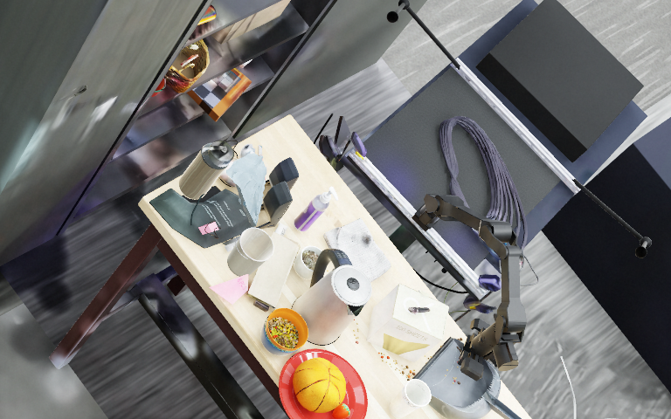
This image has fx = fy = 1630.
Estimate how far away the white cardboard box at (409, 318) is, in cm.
460.7
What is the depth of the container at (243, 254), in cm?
442.0
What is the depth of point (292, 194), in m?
4.602
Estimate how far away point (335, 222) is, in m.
4.623
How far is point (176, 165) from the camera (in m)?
5.636
